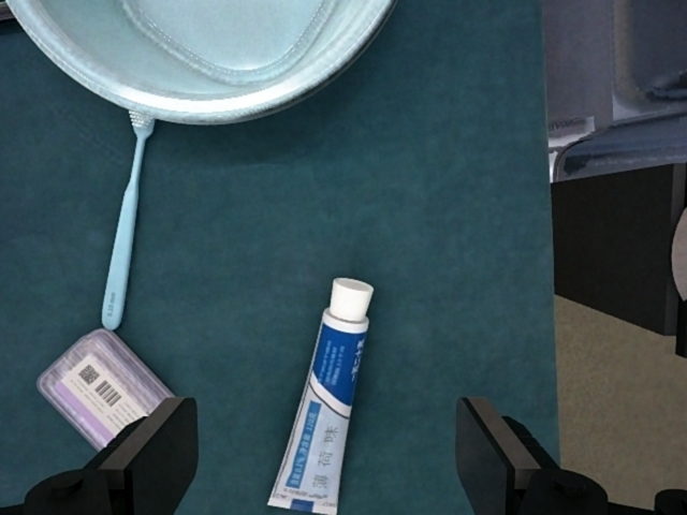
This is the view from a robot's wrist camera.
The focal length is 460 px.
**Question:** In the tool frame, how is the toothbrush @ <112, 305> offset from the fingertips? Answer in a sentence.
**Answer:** The fingertips will meet the toothbrush @ <112, 305> after a gripper-frame move of 18.1 centimeters left, 1.7 centimeters down and 24.5 centimeters forward.

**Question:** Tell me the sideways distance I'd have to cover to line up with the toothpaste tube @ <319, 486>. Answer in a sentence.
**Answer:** The TCP must translate sideways to align with the toothpaste tube @ <319, 486>, by 1.5 centimeters left.

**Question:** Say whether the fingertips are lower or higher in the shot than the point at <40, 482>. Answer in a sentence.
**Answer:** The fingertips are higher in the shot.

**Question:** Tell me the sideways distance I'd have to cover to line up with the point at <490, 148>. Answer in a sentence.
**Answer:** The TCP must translate sideways to align with the point at <490, 148>, by 12.0 centimeters right.

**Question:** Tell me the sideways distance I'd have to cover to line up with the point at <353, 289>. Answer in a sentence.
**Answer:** The TCP must translate sideways to align with the point at <353, 289>, by 1.2 centimeters right.

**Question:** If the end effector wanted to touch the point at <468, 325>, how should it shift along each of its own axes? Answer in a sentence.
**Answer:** The fingertips will meet the point at <468, 325> after a gripper-frame move of 10.7 centimeters right, 3.5 centimeters down and 25.0 centimeters forward.

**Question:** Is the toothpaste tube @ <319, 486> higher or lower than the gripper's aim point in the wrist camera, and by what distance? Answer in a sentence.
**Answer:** The TCP, moving up or down in the tool frame to center on the toothpaste tube @ <319, 486>, needs to go 16.5 centimeters down.

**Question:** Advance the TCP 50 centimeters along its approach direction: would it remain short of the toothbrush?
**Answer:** No

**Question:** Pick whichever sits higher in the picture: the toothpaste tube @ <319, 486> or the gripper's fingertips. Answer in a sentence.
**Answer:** The gripper's fingertips are higher in the picture.

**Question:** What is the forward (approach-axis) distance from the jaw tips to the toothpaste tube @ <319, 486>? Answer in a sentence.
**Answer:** Depth-wise, along the approach, the toothpaste tube @ <319, 486> lies in front of the fingers by 23.6 centimeters.

